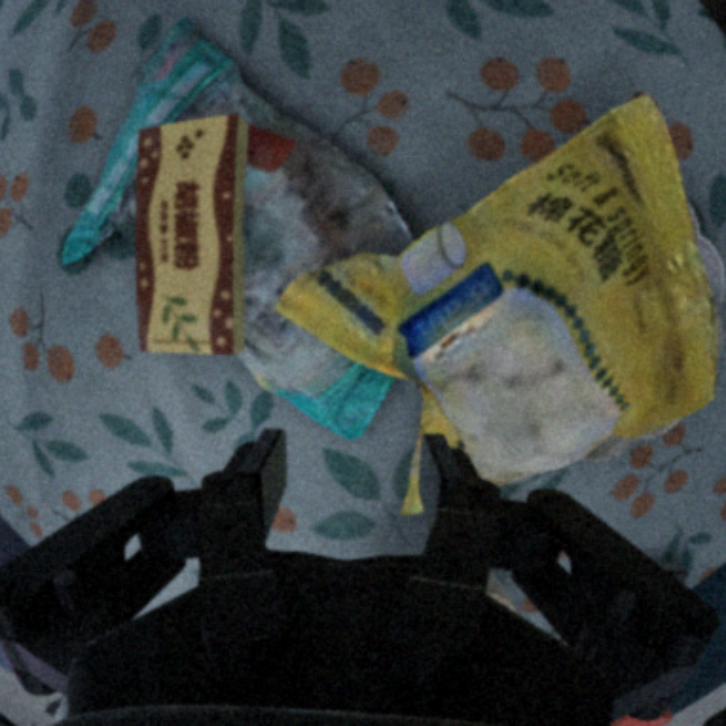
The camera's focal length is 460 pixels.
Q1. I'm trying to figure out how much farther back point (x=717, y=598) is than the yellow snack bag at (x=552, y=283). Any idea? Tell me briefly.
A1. by 129 mm

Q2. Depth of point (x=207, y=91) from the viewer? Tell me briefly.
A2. 215 mm from the camera.

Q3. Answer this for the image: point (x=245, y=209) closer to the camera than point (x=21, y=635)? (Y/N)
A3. N.

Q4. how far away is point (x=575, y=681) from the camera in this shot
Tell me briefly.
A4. Depth: 51 mm.

